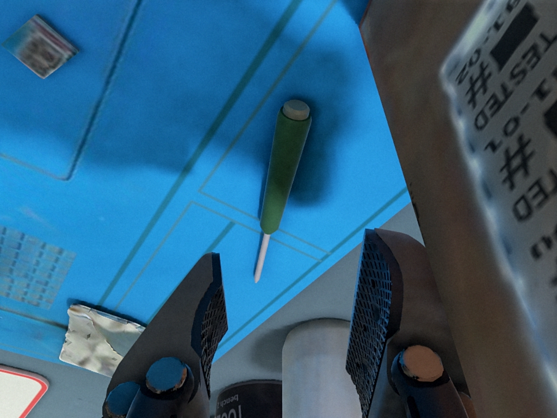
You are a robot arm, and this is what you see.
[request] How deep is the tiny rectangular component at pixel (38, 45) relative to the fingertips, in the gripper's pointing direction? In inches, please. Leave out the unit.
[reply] 1.5
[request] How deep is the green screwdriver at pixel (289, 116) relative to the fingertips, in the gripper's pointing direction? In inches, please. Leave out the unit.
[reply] 1.3
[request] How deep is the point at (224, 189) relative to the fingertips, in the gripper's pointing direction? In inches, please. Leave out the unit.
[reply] 1.9
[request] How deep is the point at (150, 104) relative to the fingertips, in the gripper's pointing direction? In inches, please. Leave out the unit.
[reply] 1.7
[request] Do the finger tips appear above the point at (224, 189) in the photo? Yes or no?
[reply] No.
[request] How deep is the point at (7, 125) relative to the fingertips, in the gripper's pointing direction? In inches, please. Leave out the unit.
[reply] 1.7
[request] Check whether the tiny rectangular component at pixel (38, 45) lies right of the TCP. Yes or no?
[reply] No.
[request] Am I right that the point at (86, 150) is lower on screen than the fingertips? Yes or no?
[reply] No.
